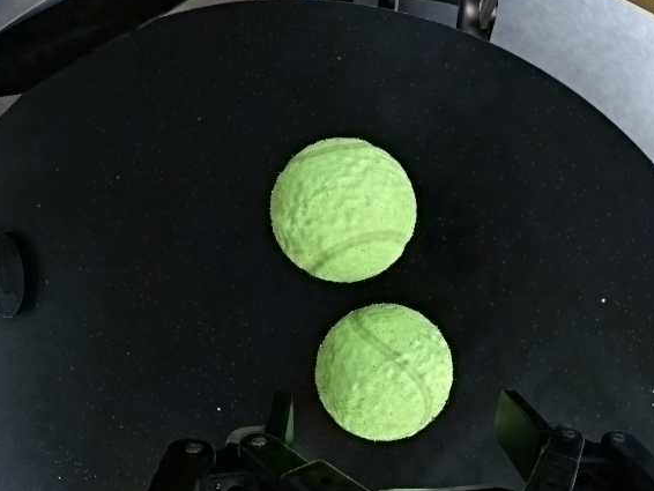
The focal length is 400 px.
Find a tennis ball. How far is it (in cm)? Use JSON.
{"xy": [384, 356], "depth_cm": 16.4}
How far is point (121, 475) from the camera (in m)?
0.297
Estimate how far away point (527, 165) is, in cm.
19.0
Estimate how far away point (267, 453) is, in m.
0.103
